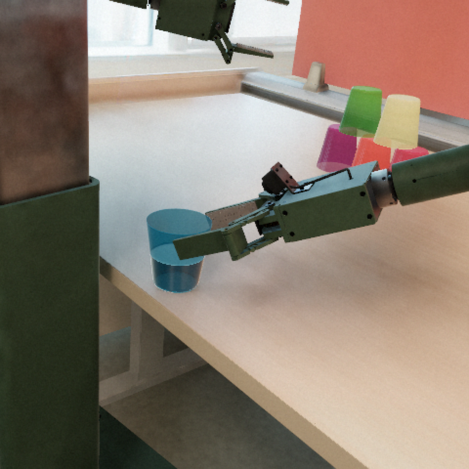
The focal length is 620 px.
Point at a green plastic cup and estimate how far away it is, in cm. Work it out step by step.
Position in the image: (362, 109)
Edge pixels: (355, 136), (370, 86)
Apparent size = √((370 - 355)² + (136 - 86)²) = 52 px
Real size ≈ 9.9 cm
Depth = focal length × real size / apparent size = 620 × 9.9 / 52 = 118.0 cm
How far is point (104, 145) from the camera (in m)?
1.269
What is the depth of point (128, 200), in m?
0.994
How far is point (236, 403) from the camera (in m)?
1.689
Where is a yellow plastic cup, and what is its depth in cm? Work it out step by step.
Position in the image: (403, 137)
Edge pixels: (394, 148), (402, 94)
Apparent size = √((402 - 394)² + (148 - 94)²) = 55 px
Real size ≈ 9.6 cm
Depth = focal length × real size / apparent size = 620 × 9.6 / 55 = 108.2 cm
